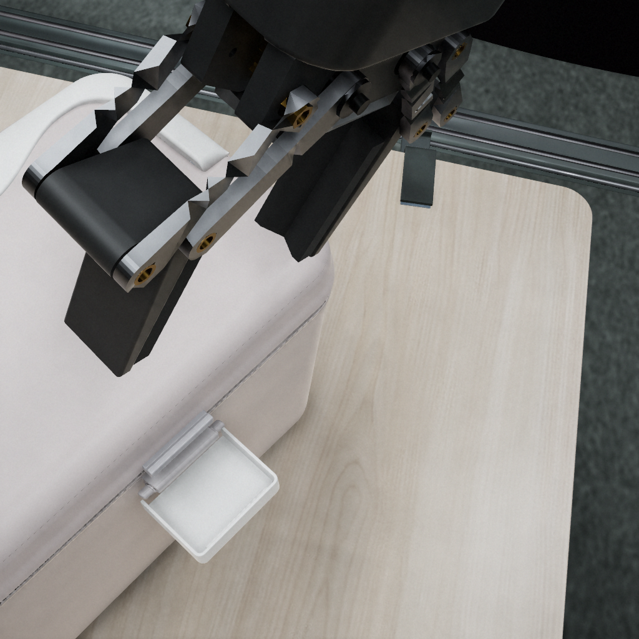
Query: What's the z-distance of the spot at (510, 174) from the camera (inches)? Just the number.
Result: 55.1
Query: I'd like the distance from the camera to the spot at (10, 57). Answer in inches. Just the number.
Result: 56.9
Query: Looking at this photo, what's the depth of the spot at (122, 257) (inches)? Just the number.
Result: 7.4
